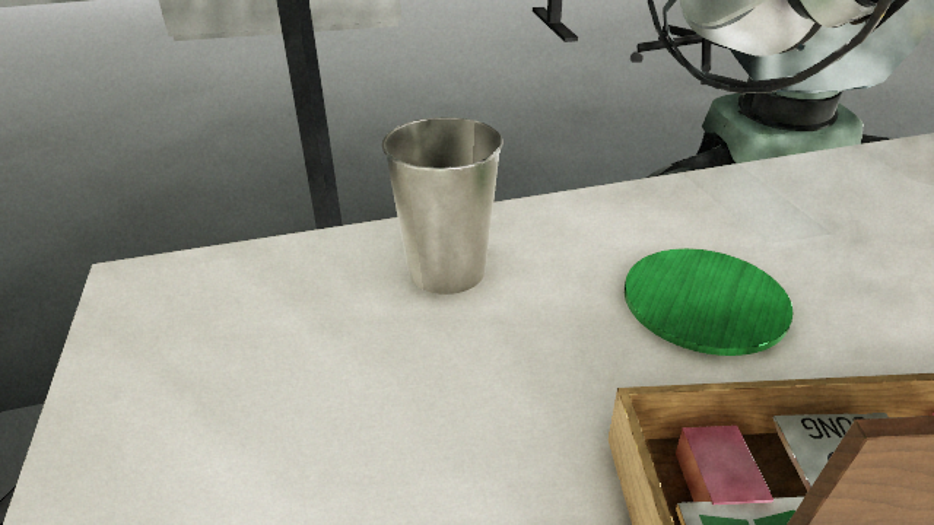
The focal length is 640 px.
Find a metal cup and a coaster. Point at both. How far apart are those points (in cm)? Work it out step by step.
Metal cup: at (451, 201), depth ≈ 31.3 cm
Coaster: at (693, 285), depth ≈ 35.1 cm
Gap across the image ≈ 13.8 cm
Depth gap = 35.1 − 31.3 = 3.8 cm
Total distance = √(gap across the image² + depth gap²) = √(13.8² + 3.8²) = 14.3 cm
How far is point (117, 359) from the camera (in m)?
0.317
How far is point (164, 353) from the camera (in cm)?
32.0
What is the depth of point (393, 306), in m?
0.347
